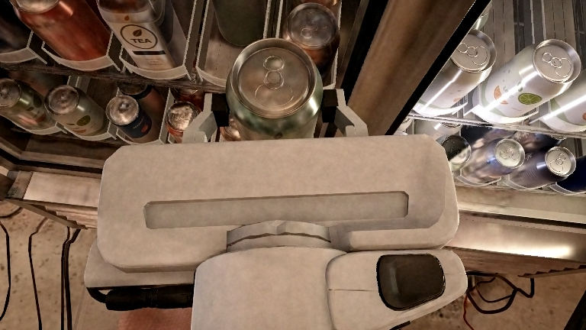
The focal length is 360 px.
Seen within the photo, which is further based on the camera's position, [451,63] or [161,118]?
[161,118]

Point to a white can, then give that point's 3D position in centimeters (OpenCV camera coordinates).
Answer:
[554, 65], at (28.8, -11.0, 39.8)

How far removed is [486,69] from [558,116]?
0.573ft

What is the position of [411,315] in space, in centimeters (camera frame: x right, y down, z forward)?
(5.1, 6.4, 15.5)

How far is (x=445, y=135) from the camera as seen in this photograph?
2.121 ft

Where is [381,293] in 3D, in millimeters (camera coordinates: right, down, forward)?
(38, 55, 156)

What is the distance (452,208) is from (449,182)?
1.7 cm

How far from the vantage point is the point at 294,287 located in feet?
0.487

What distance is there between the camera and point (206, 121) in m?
0.236

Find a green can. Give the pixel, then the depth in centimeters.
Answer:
(277,106), 22.6 centimeters

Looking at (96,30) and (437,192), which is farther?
(96,30)

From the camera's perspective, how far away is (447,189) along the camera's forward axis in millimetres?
195

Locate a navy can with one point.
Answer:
[542,163]

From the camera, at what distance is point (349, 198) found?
0.656 ft

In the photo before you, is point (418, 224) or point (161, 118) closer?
point (418, 224)

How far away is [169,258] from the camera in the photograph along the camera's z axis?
0.594 ft

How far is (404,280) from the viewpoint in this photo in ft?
0.529

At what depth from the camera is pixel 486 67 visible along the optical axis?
0.395 m

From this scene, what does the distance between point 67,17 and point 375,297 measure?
414mm

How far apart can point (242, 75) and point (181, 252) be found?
115mm
